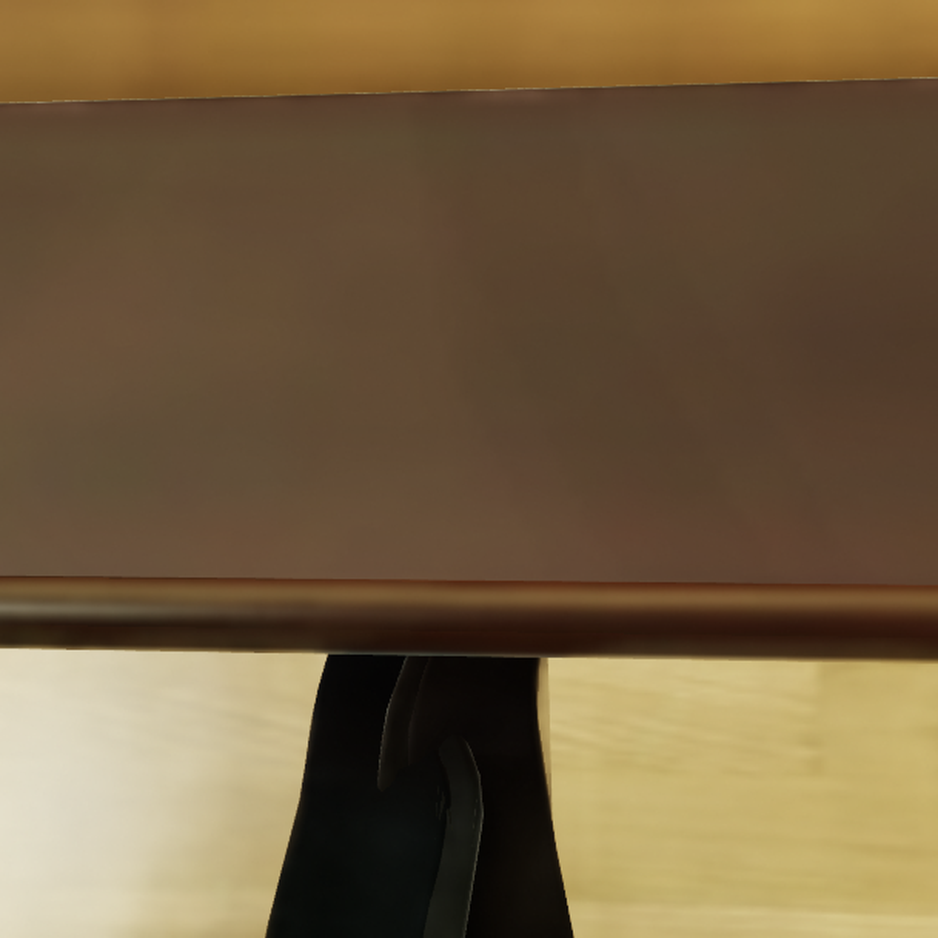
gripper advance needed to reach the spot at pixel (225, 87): 83mm
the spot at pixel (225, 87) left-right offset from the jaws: Left: 22mm
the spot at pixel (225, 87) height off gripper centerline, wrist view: Up: 21mm
